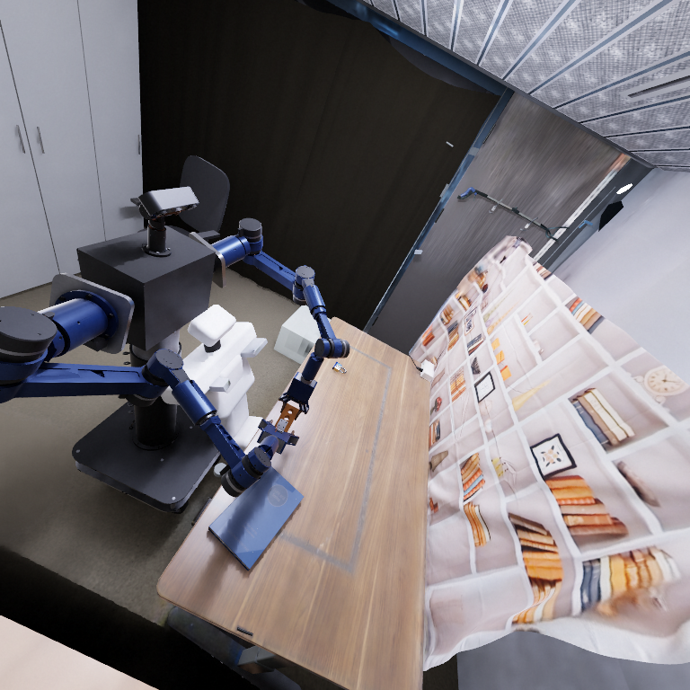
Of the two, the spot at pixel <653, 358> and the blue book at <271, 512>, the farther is the blue book at <271, 512>.
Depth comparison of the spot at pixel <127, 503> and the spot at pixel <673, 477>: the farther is the spot at pixel <127, 503>.
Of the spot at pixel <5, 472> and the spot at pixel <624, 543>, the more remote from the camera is the spot at pixel <5, 472>.
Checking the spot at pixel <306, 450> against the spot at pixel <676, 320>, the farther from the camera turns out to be the spot at pixel <676, 320>.
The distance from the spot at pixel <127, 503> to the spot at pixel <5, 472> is 0.557 metres.
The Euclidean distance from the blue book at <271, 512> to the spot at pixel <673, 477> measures 0.963 metres.
